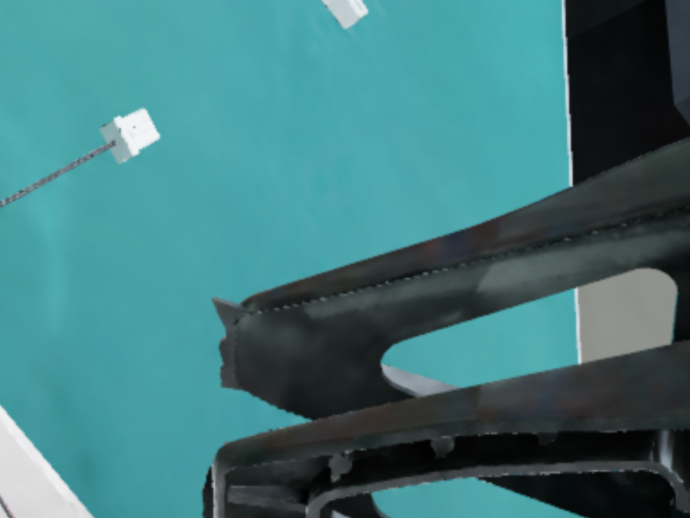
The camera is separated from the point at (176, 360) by 697 millimeters.
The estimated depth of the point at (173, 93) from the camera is 749 millimeters.
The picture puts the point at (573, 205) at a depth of 530 millimeters.
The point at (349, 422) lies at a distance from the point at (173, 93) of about 250 millimeters.
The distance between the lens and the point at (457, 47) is 905 millimeters.
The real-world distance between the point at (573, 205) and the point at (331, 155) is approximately 278 millimeters.
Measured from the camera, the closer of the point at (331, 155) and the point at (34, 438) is the point at (34, 438).
